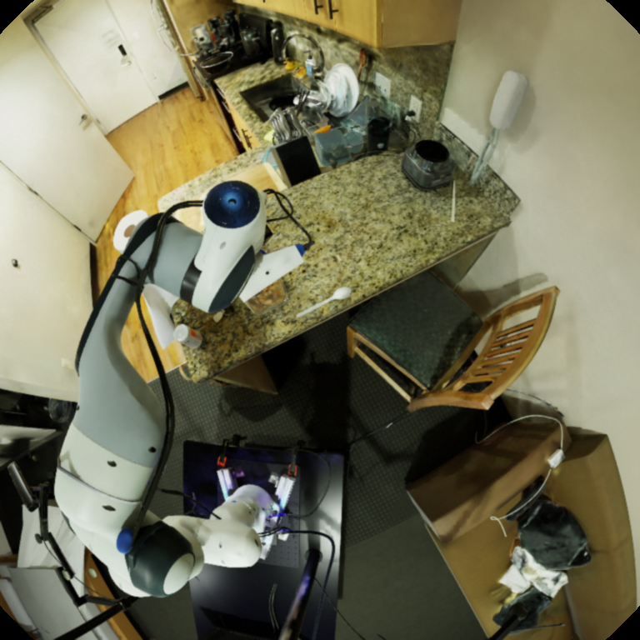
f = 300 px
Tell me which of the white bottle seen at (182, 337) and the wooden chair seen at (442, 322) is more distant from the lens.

wooden chair

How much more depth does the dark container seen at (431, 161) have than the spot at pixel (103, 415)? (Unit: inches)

24.0

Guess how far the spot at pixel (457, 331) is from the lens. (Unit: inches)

43.4

